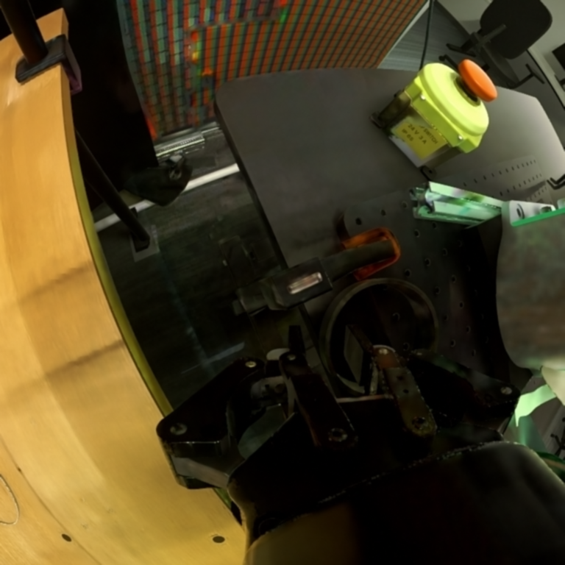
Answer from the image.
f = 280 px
the tape roll at [424, 339] to the surface at [133, 114] dist: 85 cm
the surface at [93, 322] to the surface at [282, 297] dist: 11 cm
the surface at [432, 300] to the surface at [274, 308] dist: 14 cm
the surface at [214, 19] to the surface at [387, 109] dist: 61 cm
viewer distance to the tape roll at [424, 339]: 18 cm
the surface at [214, 19] depth beyond the surface at [282, 297]: 32 cm
